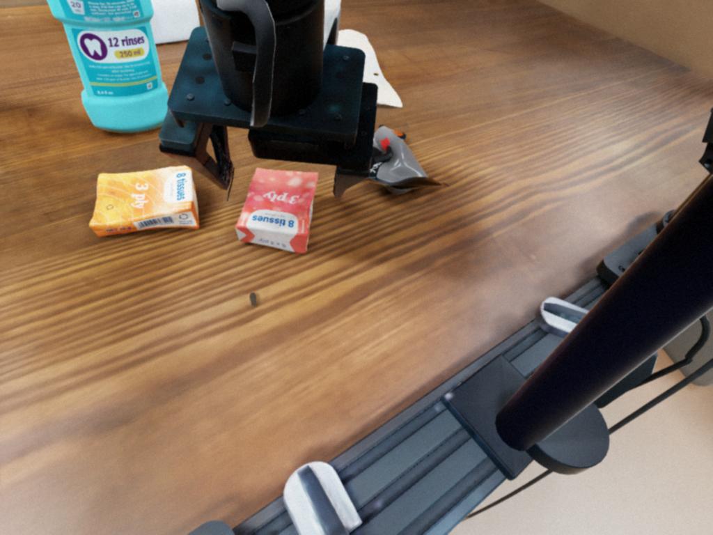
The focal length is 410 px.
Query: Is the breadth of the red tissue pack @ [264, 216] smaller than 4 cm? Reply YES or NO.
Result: NO
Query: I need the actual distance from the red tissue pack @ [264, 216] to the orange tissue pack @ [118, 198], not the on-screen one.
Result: 11.9 cm
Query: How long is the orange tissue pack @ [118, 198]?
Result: 7.6 cm
